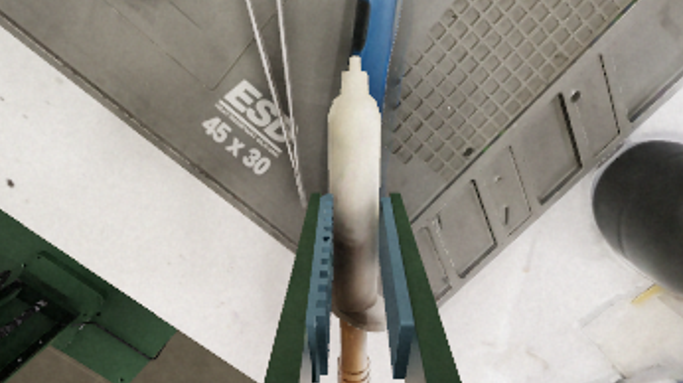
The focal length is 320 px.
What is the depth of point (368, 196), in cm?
10.6
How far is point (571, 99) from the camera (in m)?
0.16
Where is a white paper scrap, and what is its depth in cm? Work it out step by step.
Location: (626, 336)
Endpoints: (616, 367), (681, 317)
Apparent span = √((681 - 616)² + (367 - 317)²) = 82 px
Physical span ≈ 4.8 cm
Distance from the camera = focal length · physical span / apparent span = 320 · 4.8 / 82 = 18.7 cm
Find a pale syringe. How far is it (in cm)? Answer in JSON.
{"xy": [354, 380], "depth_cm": 11.8}
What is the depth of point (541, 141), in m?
0.17
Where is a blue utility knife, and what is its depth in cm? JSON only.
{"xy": [374, 4], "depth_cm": 14.2}
